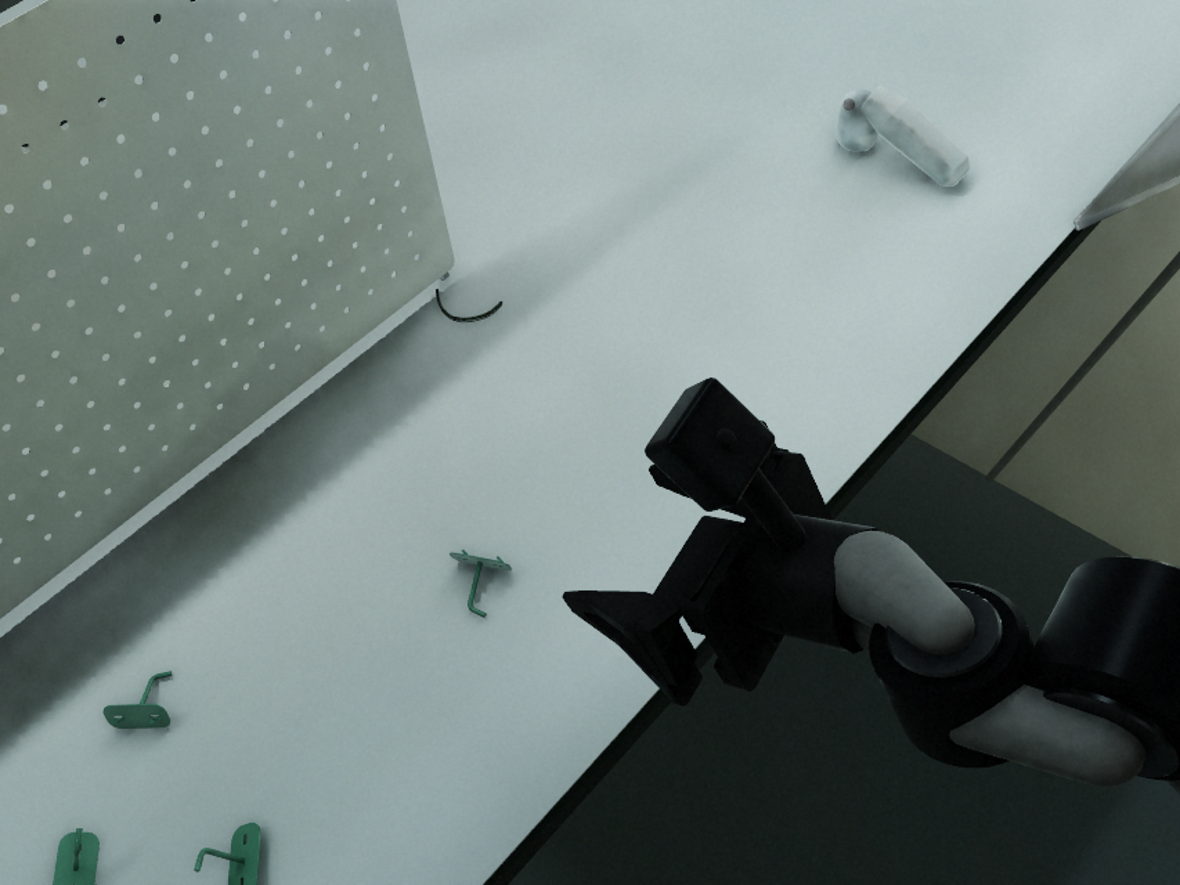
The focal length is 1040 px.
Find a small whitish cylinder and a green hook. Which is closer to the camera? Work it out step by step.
Small whitish cylinder: pixel (852, 133), depth ≈ 92.6 cm
Green hook: pixel (144, 712), depth ≈ 69.1 cm
Comparison: 69.1 < 92.6
Answer: green hook
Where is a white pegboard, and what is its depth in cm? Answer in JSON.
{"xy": [35, 114], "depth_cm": 58.0}
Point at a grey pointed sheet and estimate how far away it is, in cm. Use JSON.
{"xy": [1150, 172], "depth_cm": 83.7}
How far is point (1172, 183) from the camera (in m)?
0.838
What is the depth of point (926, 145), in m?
0.883
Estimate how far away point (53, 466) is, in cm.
71.8
